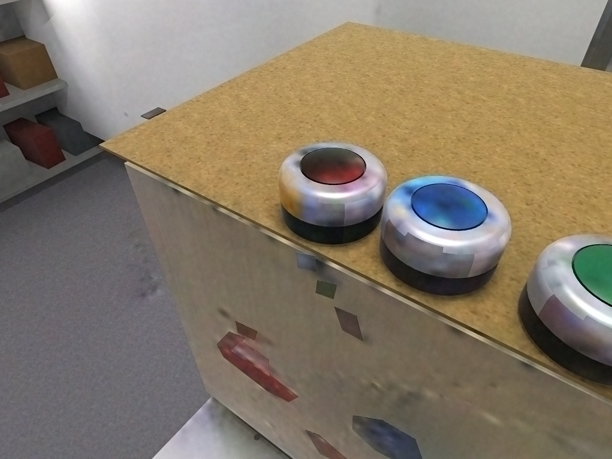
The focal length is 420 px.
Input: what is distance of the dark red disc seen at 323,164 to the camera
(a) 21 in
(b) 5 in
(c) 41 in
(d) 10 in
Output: d
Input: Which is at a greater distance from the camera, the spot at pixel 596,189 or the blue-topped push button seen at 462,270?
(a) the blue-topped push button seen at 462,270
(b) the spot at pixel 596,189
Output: b
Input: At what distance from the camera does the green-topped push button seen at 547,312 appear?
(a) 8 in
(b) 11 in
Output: a
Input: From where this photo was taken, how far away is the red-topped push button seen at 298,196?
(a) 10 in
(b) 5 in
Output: a
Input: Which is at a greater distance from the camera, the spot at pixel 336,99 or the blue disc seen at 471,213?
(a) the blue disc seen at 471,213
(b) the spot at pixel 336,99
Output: b
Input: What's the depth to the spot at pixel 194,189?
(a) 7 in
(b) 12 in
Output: b
